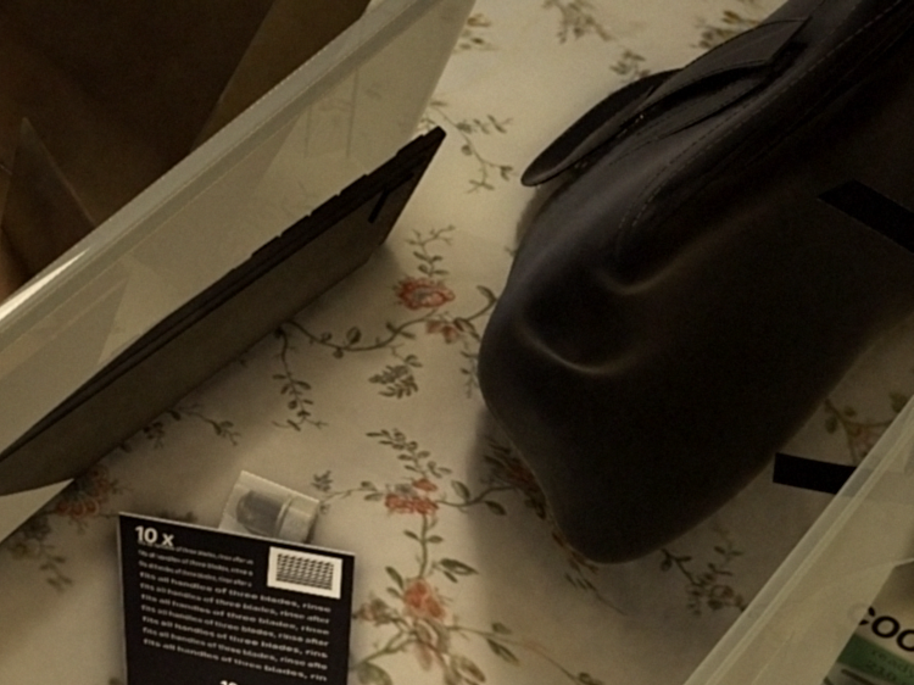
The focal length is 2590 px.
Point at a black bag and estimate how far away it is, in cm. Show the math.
Pixel: (739, 329)
Endpoints: (695, 60), (695, 527)
Size in pixels = 527 − 60 = 467 px
Real size ≈ 20.6 cm
Depth = focal length × real size / size in pixels = 2590 × 20.6 / 467 = 114.2 cm
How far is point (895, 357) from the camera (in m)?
1.291
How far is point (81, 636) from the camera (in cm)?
115.9
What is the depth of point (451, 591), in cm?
117.4
